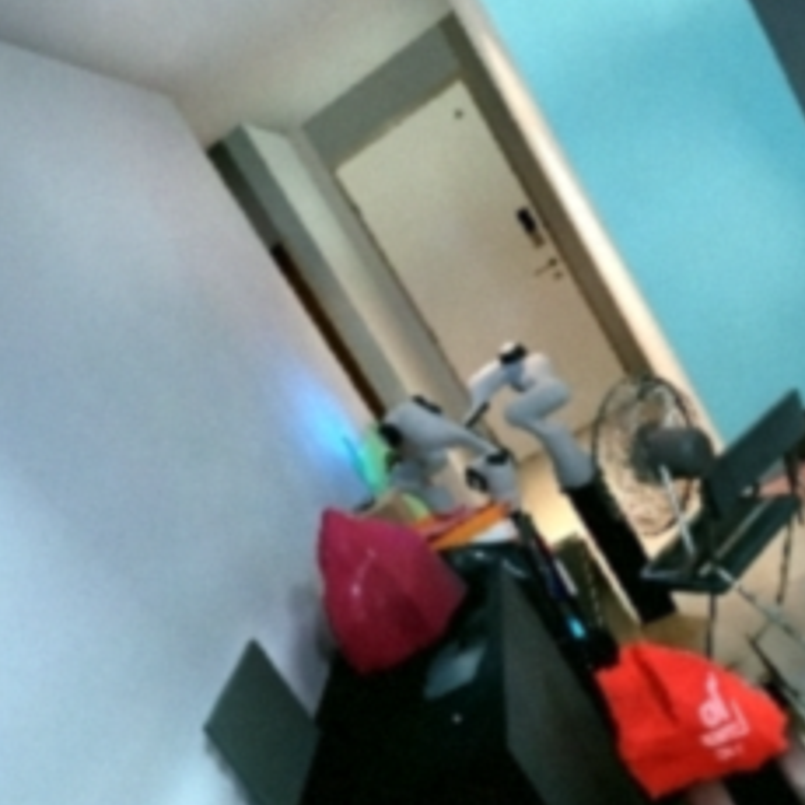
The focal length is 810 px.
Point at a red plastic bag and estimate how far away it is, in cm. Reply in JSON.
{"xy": [362, 575], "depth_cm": 180.6}
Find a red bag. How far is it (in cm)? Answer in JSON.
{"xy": [677, 691], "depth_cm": 146.7}
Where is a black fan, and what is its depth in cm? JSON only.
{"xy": [673, 453], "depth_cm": 228.2}
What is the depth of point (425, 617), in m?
1.752
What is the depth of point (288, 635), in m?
1.931
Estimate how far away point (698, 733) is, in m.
1.462
